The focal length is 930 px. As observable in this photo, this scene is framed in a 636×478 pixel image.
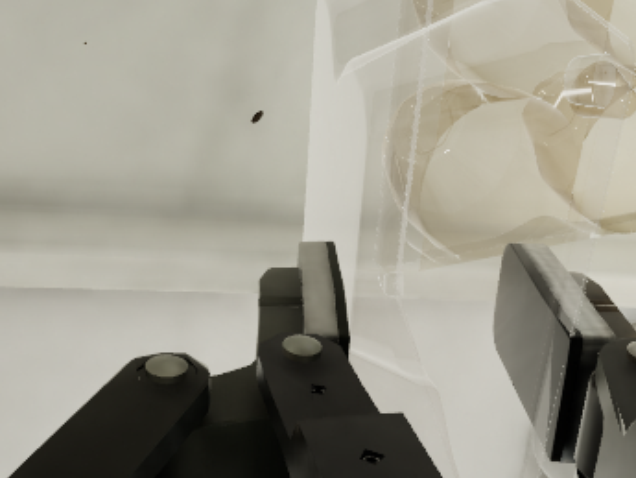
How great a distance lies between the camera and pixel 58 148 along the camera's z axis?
259mm

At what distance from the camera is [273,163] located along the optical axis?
0.287 meters

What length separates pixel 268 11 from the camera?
0.263 m

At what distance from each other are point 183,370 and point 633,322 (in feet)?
1.014

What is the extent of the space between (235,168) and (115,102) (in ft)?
0.142

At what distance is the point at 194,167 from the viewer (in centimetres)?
27.7

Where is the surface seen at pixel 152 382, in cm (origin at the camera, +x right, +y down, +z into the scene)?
(-2.1, 1.8, 11.8)

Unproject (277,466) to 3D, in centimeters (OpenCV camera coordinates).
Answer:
(-0.6, 3.0, 12.5)

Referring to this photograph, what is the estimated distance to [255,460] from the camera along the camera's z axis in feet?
0.404

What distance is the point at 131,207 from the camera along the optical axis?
273 millimetres

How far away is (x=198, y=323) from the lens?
31.3 centimetres

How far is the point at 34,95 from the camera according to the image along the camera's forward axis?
24.9 centimetres

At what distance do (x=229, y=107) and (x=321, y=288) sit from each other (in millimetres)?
137

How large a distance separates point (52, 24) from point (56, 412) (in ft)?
0.442

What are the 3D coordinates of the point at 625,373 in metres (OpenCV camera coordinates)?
(0.040, 0.018, 0.127)

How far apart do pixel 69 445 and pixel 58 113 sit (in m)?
0.166

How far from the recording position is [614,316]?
152 millimetres

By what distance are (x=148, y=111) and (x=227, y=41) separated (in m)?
0.030
